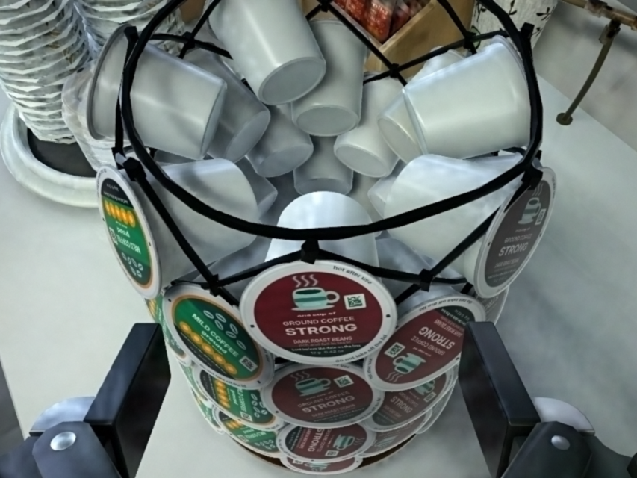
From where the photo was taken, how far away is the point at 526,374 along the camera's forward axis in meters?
0.40

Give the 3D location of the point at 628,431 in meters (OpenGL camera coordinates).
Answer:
(0.225, -0.139, -0.376)

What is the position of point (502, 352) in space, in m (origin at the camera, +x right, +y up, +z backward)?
(0.046, -0.029, -0.131)

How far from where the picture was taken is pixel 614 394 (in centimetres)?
39.1

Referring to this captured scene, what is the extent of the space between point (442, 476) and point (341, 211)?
265 millimetres

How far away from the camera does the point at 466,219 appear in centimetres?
17.3

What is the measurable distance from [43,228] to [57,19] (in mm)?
180

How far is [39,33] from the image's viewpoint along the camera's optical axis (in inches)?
16.31

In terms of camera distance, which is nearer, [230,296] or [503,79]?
[230,296]

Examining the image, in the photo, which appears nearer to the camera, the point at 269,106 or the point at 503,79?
the point at 503,79

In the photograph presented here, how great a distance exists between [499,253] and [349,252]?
0.177ft

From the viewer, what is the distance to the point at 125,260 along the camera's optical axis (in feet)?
0.63

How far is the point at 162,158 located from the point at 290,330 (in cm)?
13.2

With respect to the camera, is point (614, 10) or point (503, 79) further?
point (614, 10)

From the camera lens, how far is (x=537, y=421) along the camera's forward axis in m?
0.11

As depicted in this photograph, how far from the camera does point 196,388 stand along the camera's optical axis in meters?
0.29

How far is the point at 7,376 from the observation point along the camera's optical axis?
0.40 meters
